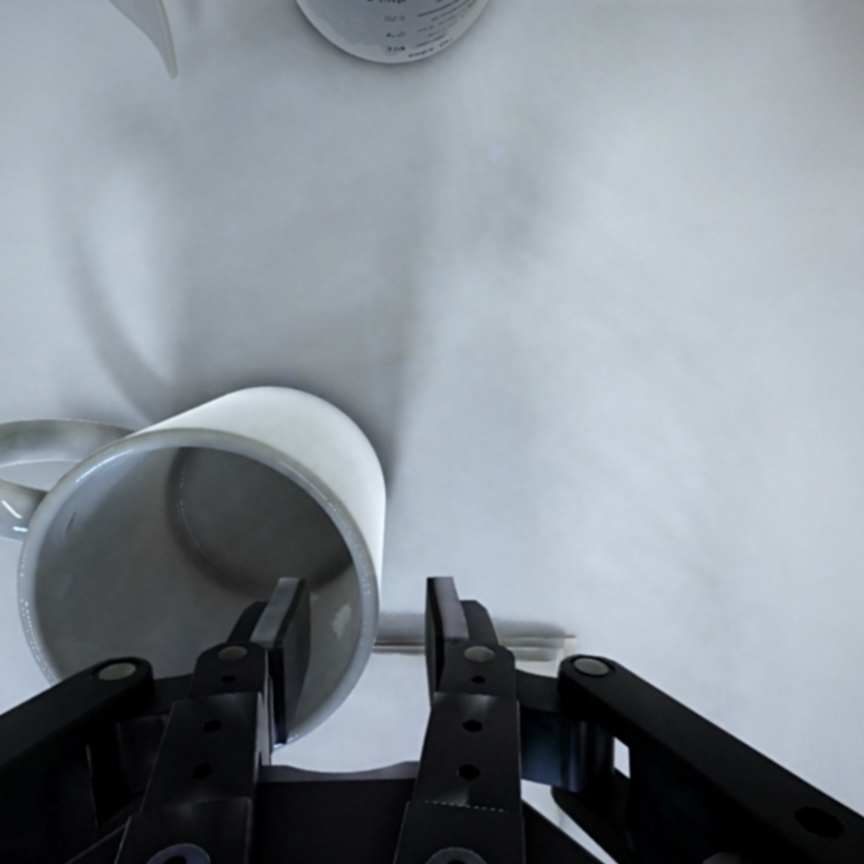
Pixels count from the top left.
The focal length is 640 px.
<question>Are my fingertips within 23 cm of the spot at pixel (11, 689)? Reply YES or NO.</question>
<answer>YES.</answer>
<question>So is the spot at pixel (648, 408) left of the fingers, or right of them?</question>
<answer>My answer: right.</answer>
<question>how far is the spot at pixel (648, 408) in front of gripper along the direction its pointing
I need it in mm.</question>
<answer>Approx. 82 mm.</answer>
